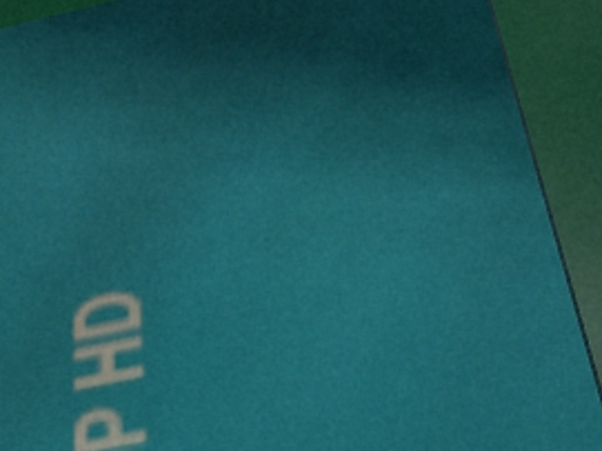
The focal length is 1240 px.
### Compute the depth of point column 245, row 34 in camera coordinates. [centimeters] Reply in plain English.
The range from the camera to point column 245, row 34 is 17cm.

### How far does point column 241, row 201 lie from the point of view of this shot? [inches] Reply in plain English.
In this image, the depth of point column 241, row 201 is roughly 6in.

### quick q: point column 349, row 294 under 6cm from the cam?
No

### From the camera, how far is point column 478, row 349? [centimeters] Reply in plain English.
In camera coordinates, point column 478, row 349 has a depth of 14cm.

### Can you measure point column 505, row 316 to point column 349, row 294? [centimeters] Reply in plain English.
As the crow flies, point column 505, row 316 to point column 349, row 294 is 2cm.

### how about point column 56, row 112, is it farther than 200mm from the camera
No

